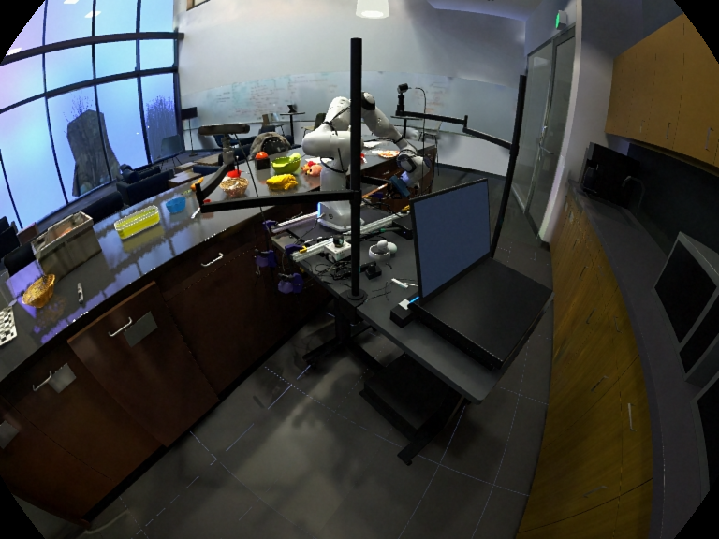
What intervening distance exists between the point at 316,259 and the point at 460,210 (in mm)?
552

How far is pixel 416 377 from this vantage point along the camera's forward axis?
4.361ft

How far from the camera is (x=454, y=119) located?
108.9 centimetres

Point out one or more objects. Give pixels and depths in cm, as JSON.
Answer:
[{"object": "cabinet door", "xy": [138, 336], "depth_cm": 79.8}, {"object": "gray crate", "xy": [48, 246], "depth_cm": 64.5}, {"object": "round basket", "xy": [36, 294], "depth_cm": 60.9}, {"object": "dark brown wooden panel", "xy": [246, 236], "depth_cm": 120.0}]

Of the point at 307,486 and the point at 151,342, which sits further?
the point at 307,486

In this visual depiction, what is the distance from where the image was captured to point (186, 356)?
102.9cm

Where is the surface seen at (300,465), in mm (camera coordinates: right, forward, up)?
(-280, 1106, -925)

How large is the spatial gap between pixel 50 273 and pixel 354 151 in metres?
1.294

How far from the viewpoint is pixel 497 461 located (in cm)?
108.9

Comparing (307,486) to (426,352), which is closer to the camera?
(426,352)

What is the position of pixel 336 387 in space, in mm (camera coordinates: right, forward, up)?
(-128, 1497, -661)

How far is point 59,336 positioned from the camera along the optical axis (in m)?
0.522

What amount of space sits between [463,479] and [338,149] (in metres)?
1.579

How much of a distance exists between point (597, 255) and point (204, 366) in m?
2.198

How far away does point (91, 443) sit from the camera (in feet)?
2.079

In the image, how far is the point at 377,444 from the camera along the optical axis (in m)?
1.216

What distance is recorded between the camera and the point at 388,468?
111.1cm

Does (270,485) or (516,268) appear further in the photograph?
(516,268)
